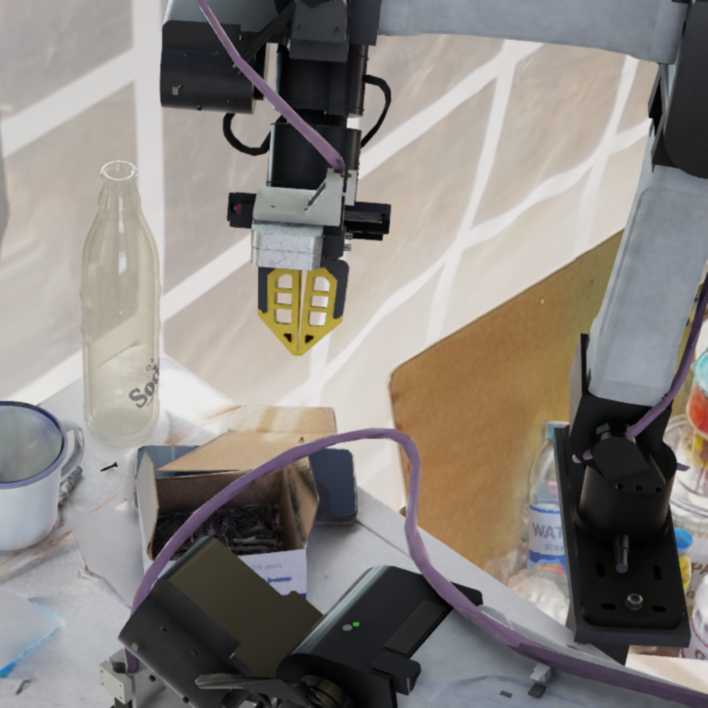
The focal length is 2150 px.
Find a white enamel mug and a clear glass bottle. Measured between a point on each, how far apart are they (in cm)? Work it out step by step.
White enamel mug: pixel (17, 510), depth ≈ 152.1 cm
Clear glass bottle: pixel (116, 402), depth ≈ 160.2 cm
Gap in the image plane ≈ 9.9 cm
Depth gap = 160.2 - 152.1 = 8.1 cm
Total distance = sqrt(gap in the image plane^2 + depth gap^2) = sqrt(9.9^2 + 8.1^2) = 12.8 cm
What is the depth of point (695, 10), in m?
1.239
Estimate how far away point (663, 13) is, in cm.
126.0
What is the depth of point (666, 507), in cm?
153.7
